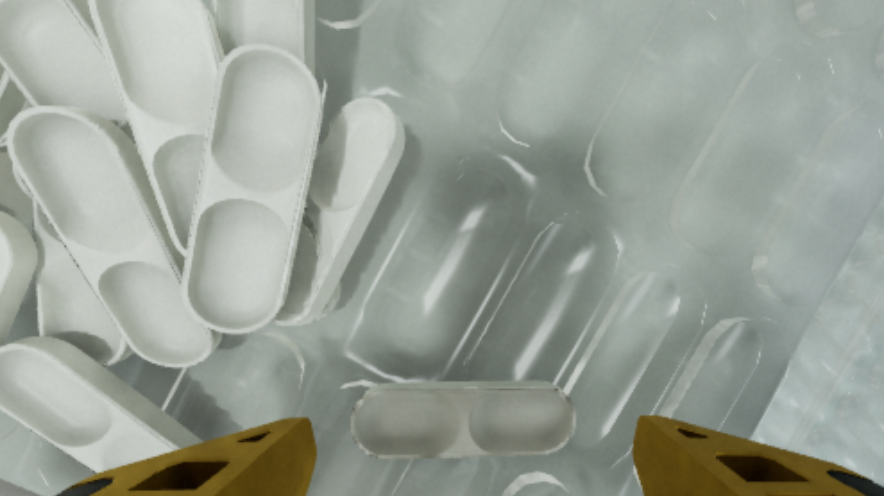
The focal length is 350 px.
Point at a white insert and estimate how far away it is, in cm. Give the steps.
Pixel: (412, 410)
Edge pixels: (349, 421), (576, 417)
Apparent size = sqrt((576 - 349)**2 + (421 - 417)**2) = 227 px
Actual size ~ 6.4 cm
Distance from the camera = focal length * actual size / apparent size = 350 * 6.4 / 227 = 9.9 cm
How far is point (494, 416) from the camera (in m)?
0.103
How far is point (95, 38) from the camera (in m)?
0.075
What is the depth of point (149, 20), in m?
0.075
